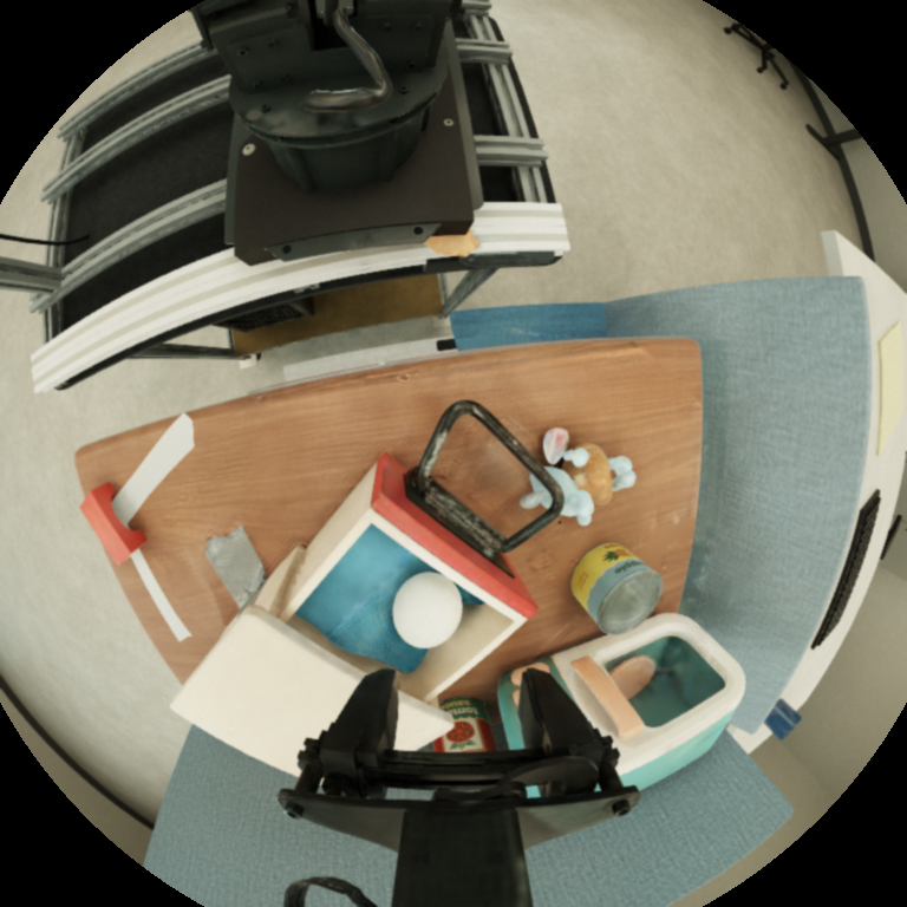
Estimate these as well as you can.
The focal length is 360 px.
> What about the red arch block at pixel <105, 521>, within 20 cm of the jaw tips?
No
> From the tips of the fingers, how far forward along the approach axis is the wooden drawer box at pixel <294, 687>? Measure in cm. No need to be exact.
3 cm
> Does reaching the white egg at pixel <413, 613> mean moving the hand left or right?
Left
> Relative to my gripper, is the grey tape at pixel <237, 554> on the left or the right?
Left
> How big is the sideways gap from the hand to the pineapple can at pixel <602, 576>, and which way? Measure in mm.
Right 115 mm
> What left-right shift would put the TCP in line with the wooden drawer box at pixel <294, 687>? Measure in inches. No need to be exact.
Left 4 in
